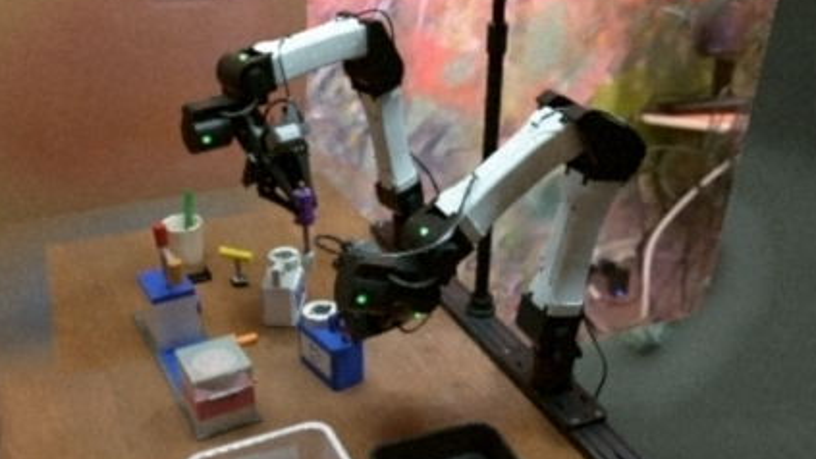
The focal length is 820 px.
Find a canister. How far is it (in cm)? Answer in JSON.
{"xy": [290, 288], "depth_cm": 136.6}
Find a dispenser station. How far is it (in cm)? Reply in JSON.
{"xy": [213, 380], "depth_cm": 112.3}
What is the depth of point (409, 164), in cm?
149.3
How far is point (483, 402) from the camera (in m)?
1.231
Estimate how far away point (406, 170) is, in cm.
149.0
